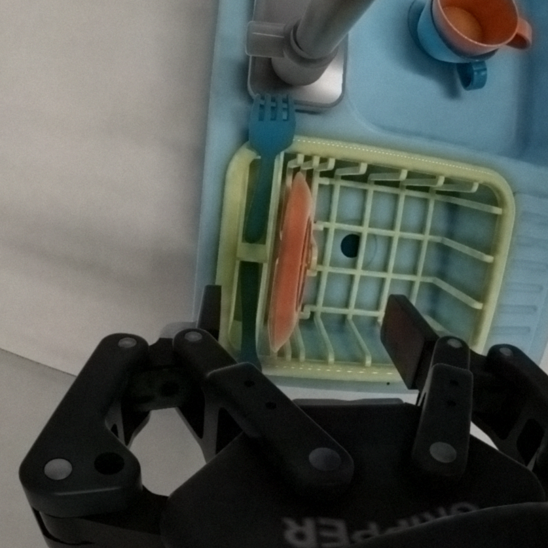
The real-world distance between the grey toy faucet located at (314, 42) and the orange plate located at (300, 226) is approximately 8.3 cm.
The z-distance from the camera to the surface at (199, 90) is 29.8 cm.
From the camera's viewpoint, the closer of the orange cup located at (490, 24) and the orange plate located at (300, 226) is the orange plate.
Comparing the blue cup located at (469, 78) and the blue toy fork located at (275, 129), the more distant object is the blue cup.
